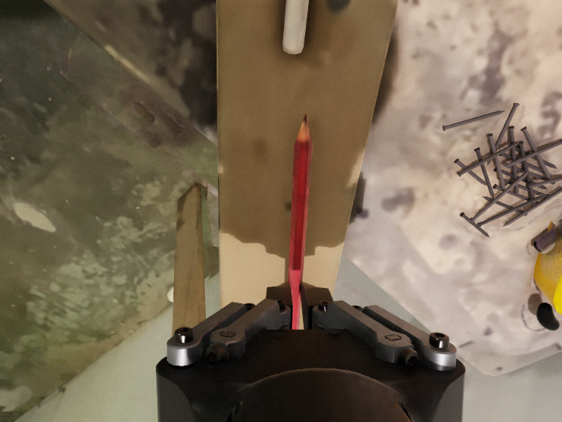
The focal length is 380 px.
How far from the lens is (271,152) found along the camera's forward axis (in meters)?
0.217

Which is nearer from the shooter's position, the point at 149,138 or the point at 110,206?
the point at 149,138

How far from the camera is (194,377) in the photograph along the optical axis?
107 mm

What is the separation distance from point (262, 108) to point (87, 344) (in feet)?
4.981

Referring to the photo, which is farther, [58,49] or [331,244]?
[58,49]

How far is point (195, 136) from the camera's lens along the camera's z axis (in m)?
0.940

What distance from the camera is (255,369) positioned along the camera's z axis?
0.111m

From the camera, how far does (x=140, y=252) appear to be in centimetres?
115.8

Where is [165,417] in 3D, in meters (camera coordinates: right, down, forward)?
(-0.033, 0.059, 0.110)

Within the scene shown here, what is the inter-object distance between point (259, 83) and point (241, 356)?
13.5cm

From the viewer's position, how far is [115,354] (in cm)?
135.6

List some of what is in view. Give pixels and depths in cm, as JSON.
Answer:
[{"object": "dark nail", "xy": [518, 179], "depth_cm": 23.6}, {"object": "red pencil", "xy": [303, 157], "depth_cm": 17.4}]

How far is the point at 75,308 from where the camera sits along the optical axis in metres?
1.312

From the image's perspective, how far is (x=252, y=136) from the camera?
21.2cm

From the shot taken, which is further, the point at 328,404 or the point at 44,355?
the point at 44,355

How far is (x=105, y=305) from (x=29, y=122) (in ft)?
2.128

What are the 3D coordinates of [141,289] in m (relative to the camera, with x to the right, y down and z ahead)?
(-0.457, 0.255, 1.247)

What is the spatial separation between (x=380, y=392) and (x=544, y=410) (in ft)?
1.363
